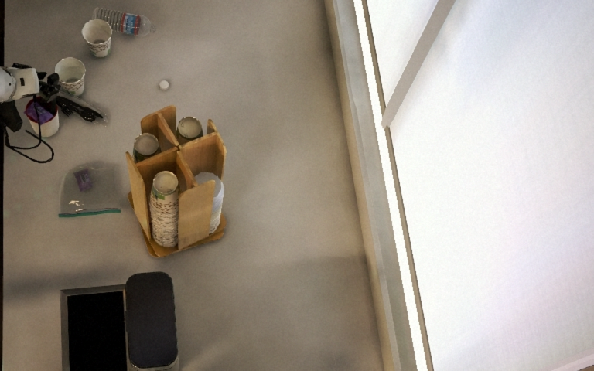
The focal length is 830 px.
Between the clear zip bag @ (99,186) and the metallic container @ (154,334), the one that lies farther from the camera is the clear zip bag.
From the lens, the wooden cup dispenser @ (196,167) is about 2.1 m away.
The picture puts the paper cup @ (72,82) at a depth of 2.5 m.
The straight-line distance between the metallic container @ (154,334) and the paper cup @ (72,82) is 0.9 m.
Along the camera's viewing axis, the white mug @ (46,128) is 2.4 m out.
